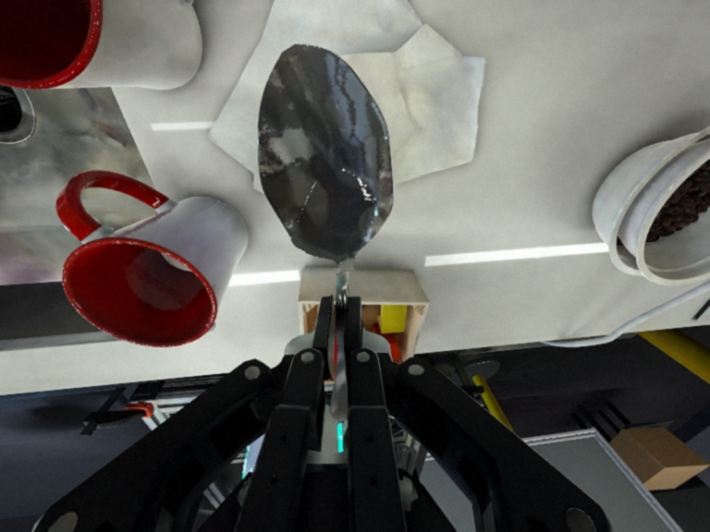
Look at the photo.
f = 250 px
- How much left-right adjustment before the fingers are lined up with the white round container seen at (605, 203), in inches? Return JSON. Use signs: + is right.
- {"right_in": 10.3}
- Am I supposed to move up or down in my camera frame to point at the white round container seen at (605, 203)? Return JSON.
- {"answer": "up"}
- remaining TCP advance to the white round container seen at (605, 203), in inches? Return JSON.
- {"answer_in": 5.8}
- Quick check: fingertips to the red white mug seen at (159, 306), along the approach axis, how far, in inches? Return JSON.
- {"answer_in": 2.2}
- How far left/right must the TCP travel to sit in line with the long thin white rod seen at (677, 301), in inches? Return JSON. Count right as positive.
- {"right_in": 15.0}
- Tell me whether the jaws would still fall short of the long thin white rod once pushed 6 inches along their axis. Return JSON.
- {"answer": false}
- Estimate the left/right move needed to align the gripper with the red white mug seen at (159, 306). In inches, please. Return JSON. Use signs: + is right.
- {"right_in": -6.1}
